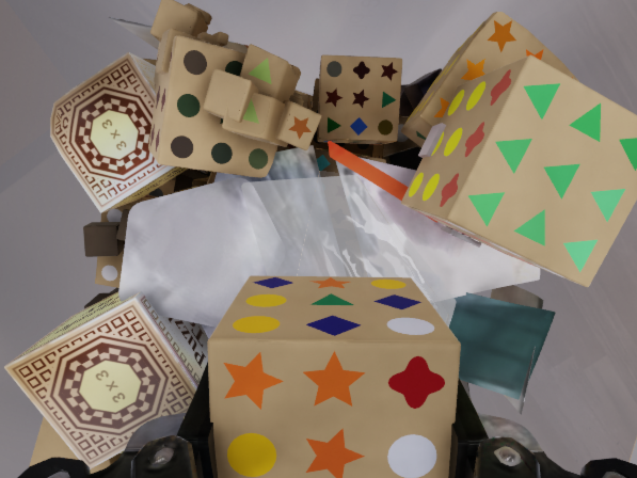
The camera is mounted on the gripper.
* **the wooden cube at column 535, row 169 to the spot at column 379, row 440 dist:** 95 mm
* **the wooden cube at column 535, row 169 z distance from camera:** 139 mm
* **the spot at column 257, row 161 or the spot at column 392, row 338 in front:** the spot at column 392, row 338
